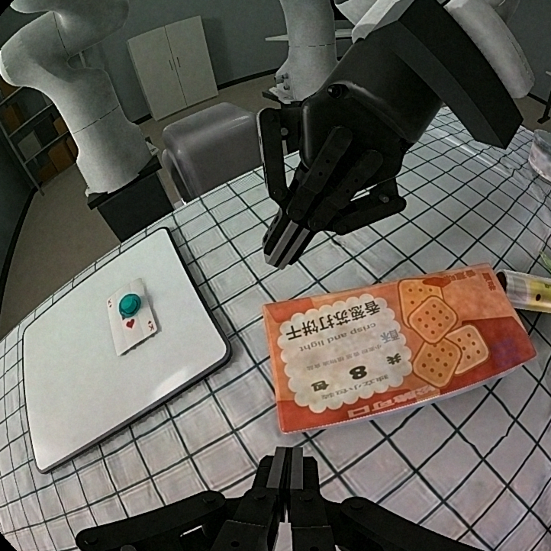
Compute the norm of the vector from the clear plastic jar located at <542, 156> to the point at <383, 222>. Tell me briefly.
38.3cm
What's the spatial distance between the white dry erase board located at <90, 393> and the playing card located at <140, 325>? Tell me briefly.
Somewhere around 9.7cm.
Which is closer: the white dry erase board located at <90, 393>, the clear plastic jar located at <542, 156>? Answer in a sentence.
The white dry erase board sits closer.
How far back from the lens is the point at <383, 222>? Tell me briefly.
Maybe 30.7cm.
